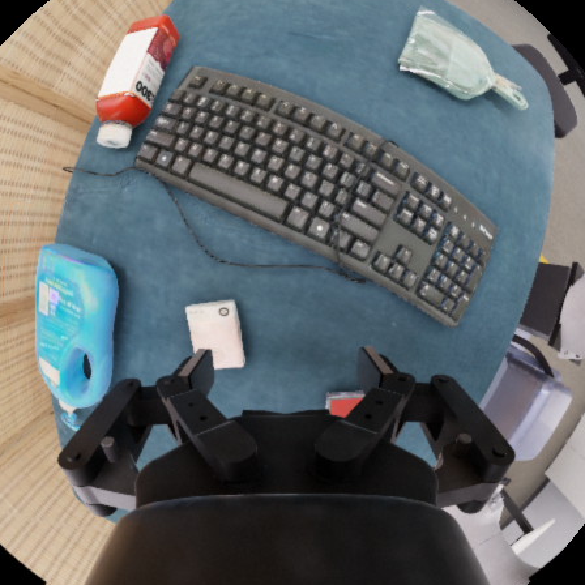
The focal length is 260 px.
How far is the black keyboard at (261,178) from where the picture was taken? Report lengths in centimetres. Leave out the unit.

24.1

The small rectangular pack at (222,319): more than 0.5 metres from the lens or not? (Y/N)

N.

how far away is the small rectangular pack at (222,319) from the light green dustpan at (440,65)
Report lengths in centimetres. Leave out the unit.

42.5

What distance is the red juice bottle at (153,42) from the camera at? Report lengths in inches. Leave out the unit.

6.7

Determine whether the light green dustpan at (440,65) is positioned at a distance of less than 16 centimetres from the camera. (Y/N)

N.

